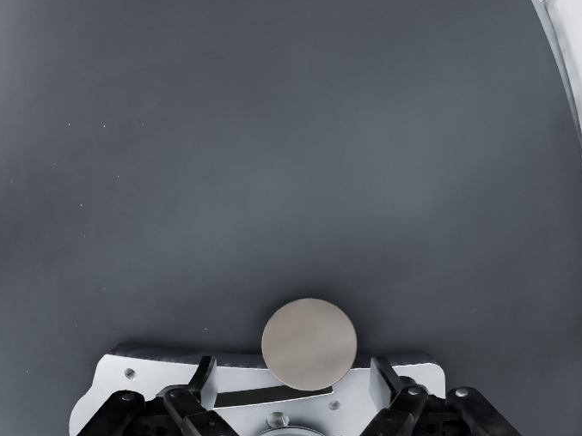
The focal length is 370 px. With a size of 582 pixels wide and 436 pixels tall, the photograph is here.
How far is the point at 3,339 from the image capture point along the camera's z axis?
0.230 m

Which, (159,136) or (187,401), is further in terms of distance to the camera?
(159,136)

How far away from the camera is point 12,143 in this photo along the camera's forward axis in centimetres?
21.9

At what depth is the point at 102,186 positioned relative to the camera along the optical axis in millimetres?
221

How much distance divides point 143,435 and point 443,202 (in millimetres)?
209

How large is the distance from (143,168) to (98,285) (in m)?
0.088

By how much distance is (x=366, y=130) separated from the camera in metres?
0.219

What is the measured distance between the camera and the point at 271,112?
8.59 inches

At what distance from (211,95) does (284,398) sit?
0.196m

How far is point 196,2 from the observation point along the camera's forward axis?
0.213 meters

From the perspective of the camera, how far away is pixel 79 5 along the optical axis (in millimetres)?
212

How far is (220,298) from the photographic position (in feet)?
0.742

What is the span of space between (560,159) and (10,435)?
1.771ft

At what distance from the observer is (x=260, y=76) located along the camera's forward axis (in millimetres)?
216

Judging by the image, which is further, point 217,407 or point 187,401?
point 217,407

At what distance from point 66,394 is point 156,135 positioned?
8.62 inches

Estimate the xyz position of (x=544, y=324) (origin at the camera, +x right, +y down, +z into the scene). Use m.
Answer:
(0.196, 0.085, 0.228)

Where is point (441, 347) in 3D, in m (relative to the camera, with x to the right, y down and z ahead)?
(0.104, 0.090, 0.228)

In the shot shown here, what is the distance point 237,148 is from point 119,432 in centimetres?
16.9

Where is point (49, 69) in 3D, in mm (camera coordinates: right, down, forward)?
(-181, -109, 216)
